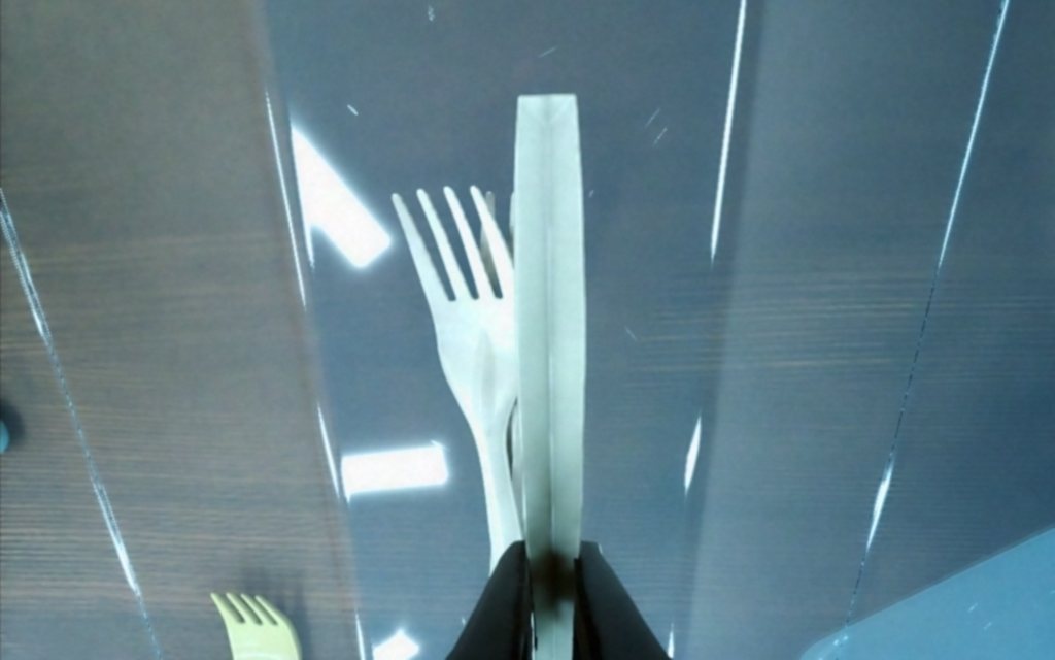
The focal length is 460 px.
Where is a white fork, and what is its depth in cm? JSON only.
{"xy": [547, 539], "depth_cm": 8.3}
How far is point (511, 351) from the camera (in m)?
0.122
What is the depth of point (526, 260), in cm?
6.7
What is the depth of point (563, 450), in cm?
7.7
